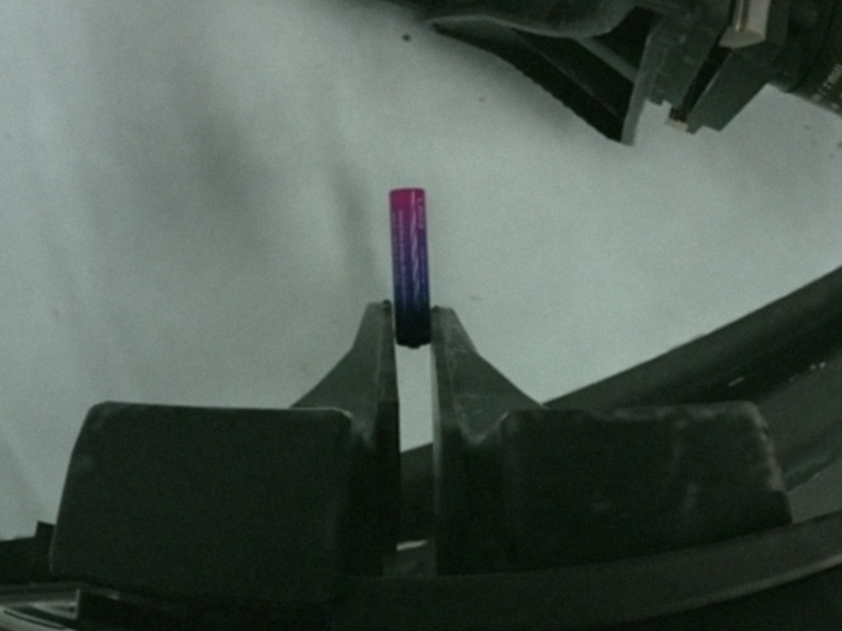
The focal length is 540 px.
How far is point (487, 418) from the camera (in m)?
0.072
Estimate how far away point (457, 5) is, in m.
0.153
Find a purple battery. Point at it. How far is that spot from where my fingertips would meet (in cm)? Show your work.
Where the fingertips would meet: pixel (411, 302), depth ≈ 14.2 cm
Purple battery: pixel (404, 310), depth ≈ 14.5 cm
Ahead = object depth - fingertip depth = 14.5 - 14.2 = 0.3 cm
Right of the fingertips ≈ -0.2 cm
Down from the fingertips ≈ 0.2 cm
Straight-line distance = √(ahead² + right² + down²) = √(0.3² + (-0.2)² + 0.2²) = 0.4 cm
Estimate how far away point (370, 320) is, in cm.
12.7
